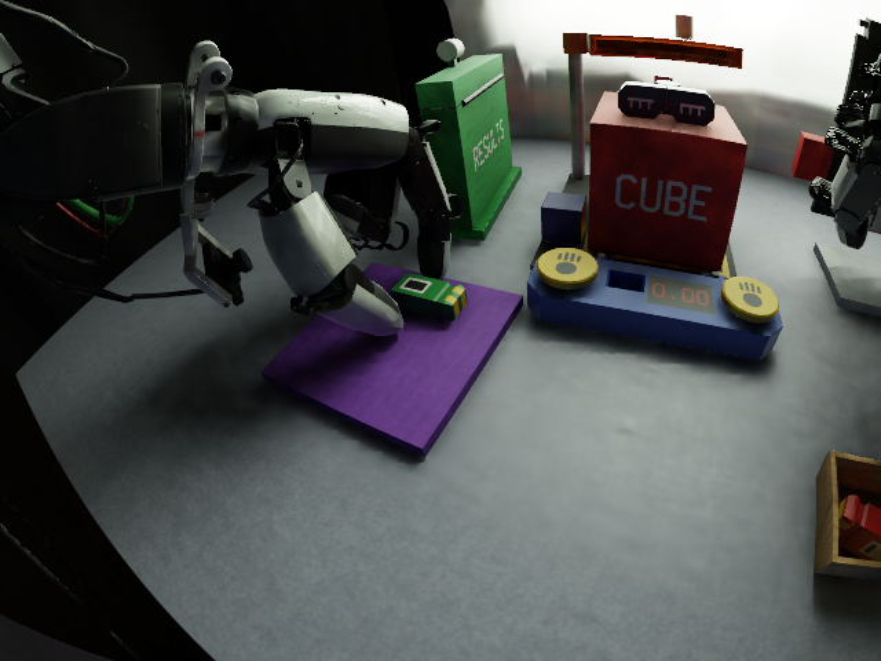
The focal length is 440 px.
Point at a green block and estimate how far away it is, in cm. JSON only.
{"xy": [442, 302], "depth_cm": 25.6}
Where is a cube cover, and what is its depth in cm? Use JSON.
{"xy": [633, 163], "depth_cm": 24.6}
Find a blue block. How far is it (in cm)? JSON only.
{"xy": [558, 211], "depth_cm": 29.7}
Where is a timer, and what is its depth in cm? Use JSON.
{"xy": [558, 292], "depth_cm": 25.0}
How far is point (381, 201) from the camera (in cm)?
26.4
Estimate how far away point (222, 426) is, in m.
0.238
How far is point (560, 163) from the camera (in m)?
0.443
